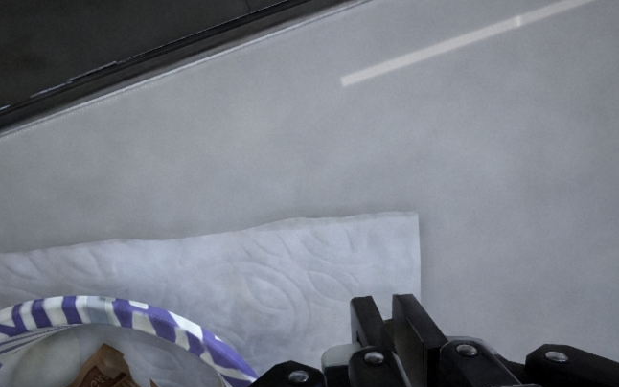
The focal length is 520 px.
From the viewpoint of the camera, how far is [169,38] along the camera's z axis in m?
1.01

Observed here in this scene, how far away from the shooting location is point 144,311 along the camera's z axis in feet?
0.63

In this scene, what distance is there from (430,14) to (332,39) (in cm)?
3.8

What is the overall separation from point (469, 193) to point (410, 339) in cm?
10.0

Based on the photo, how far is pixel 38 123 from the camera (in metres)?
0.20

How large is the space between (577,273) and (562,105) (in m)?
0.08

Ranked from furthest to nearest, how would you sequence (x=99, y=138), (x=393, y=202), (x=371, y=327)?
1. (x=393, y=202)
2. (x=99, y=138)
3. (x=371, y=327)

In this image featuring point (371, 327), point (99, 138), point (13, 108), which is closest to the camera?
point (371, 327)

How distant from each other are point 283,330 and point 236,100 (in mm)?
106

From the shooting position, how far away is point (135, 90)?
20.2 cm

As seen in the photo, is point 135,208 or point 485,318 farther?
point 485,318

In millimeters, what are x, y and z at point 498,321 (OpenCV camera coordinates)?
(90, 61, 250)

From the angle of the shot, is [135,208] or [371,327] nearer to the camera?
[371,327]

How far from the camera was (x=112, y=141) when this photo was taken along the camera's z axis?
207 millimetres

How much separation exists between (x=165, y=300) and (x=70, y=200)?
5.8 cm

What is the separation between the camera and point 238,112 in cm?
20.8

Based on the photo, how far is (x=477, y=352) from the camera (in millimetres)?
123

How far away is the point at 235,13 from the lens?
39.70 inches

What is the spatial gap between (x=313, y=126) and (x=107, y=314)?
0.351 ft

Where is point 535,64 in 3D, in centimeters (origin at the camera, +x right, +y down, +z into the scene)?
(9.0, -5.1, 21.3)

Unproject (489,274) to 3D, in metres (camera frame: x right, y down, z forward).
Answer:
(0.082, 0.037, 0.241)

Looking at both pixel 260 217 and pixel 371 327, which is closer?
pixel 371 327

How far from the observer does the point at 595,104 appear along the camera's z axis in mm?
220
